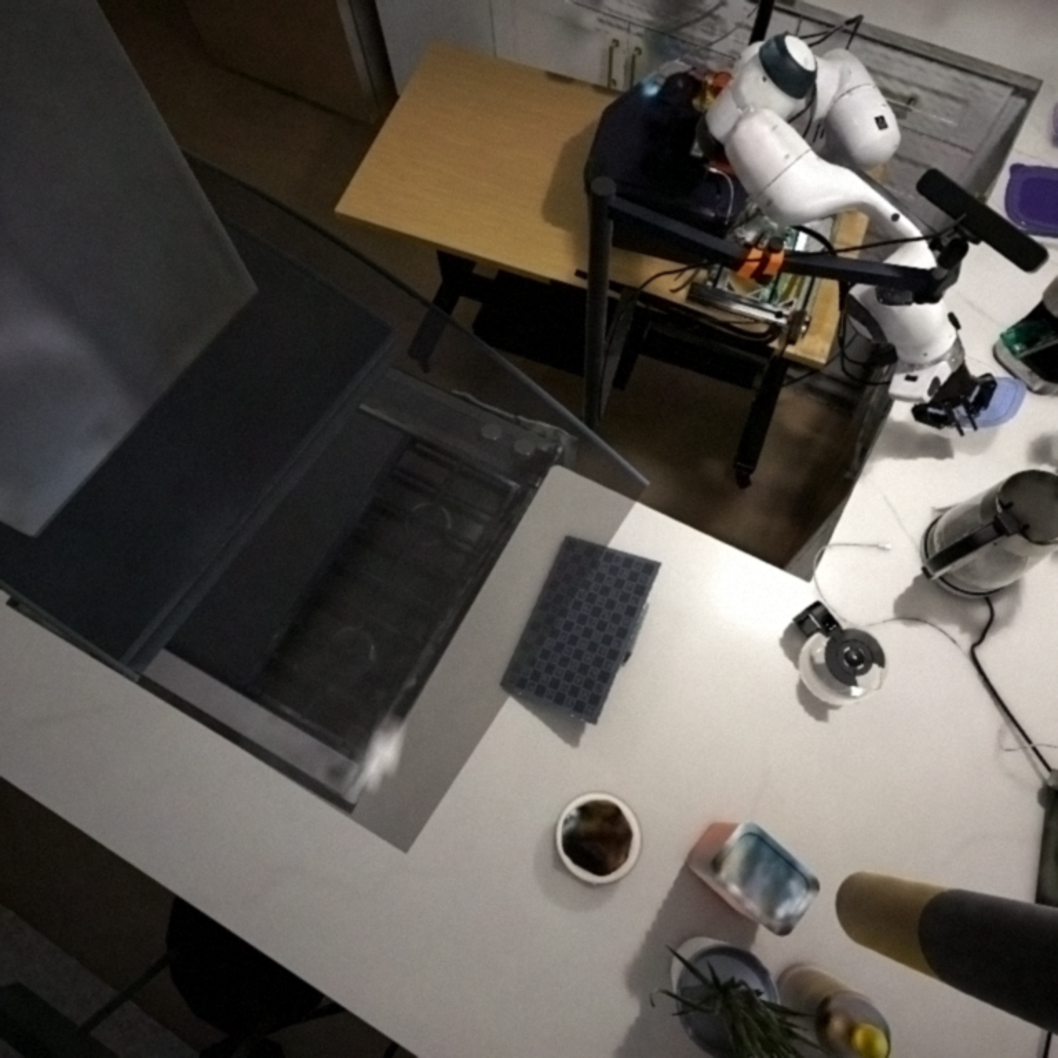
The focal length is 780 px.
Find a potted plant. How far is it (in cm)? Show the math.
Position in the image: (715, 1011)
Edges: (706, 1053), (772, 978)
Size in pixels = √((772 - 706)² + (1053 - 978)²) = 100 px
True size ≈ 12.3 cm
Distance from the camera = focal length · true size / size in pixels = 780 · 12.3 / 100 = 95.9 cm
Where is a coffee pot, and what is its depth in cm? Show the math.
Position in the image: (841, 670)
Edges: (812, 694), (854, 624)
Size in pixels = √((854 - 812)² + (694 - 624)²) = 82 px
True size ≈ 13.5 cm
Distance from the camera = focal length · true size / size in pixels = 780 · 13.5 / 82 = 128.4 cm
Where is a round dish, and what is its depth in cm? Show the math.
Position in the image: (576, 869)
Edges: (553, 838), (643, 838)
Size in pixels = 643 - 553 = 90 px
True size ≈ 13.6 cm
Distance from the camera = focal length · true size / size in pixels = 780 · 13.6 / 90 = 117.9 cm
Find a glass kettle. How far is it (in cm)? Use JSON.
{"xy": [971, 548], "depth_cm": 116.8}
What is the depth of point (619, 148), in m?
1.695
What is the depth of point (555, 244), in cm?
185.5
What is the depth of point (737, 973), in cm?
101.7
